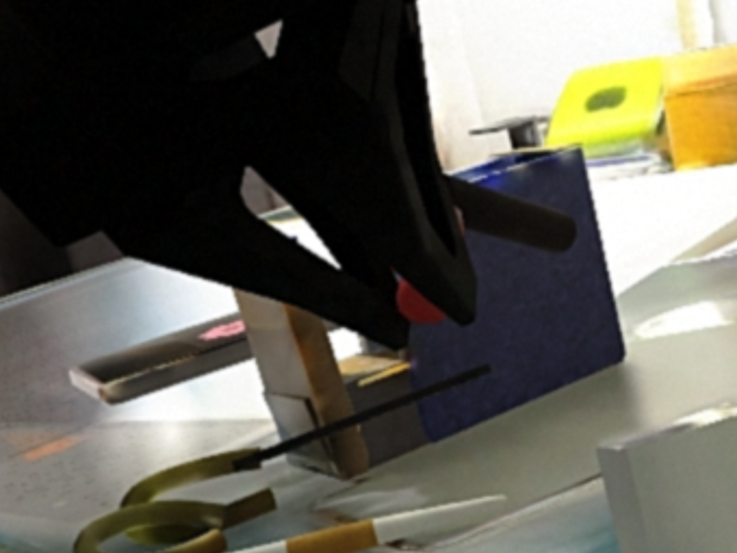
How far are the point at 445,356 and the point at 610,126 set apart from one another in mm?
547

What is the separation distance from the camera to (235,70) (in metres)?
0.32

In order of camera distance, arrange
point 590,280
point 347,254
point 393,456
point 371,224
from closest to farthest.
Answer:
point 371,224 < point 347,254 < point 393,456 < point 590,280

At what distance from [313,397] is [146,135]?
0.747ft

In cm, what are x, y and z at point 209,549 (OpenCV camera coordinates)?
(-4.7, 8.1, 45.5)

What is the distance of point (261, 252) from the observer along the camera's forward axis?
30.3 centimetres

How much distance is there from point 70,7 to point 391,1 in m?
0.06

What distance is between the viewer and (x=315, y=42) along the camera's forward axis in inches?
10.84

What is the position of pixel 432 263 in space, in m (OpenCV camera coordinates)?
(0.013, -0.003, 0.313)

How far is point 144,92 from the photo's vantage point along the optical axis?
0.888 ft

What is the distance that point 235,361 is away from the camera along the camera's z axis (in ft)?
2.32

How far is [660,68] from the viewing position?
1023 mm

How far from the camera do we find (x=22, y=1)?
27.2cm

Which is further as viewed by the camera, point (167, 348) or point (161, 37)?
point (167, 348)

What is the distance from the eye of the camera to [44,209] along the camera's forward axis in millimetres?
290

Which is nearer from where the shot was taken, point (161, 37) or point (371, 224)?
point (161, 37)

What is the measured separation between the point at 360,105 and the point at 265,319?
0.25 metres
